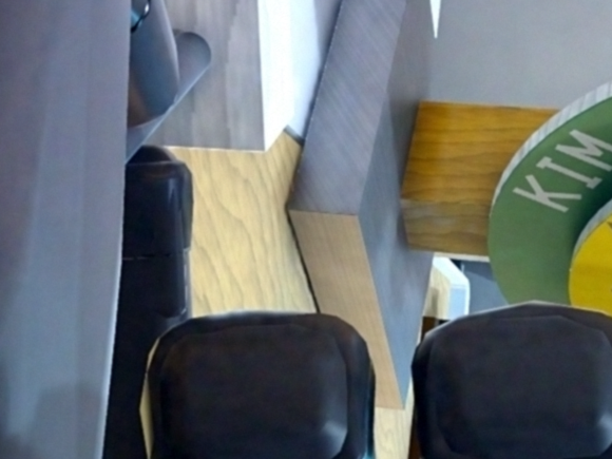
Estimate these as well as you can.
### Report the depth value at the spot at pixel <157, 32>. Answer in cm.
around 13 centimetres

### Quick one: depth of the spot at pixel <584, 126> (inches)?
around 11 inches

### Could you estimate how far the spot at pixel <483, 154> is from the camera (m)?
around 0.33 metres

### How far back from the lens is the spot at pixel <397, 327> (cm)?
around 34 centimetres

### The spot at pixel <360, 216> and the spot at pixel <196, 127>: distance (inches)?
around 4 inches

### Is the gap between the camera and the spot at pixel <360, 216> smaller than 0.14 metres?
no

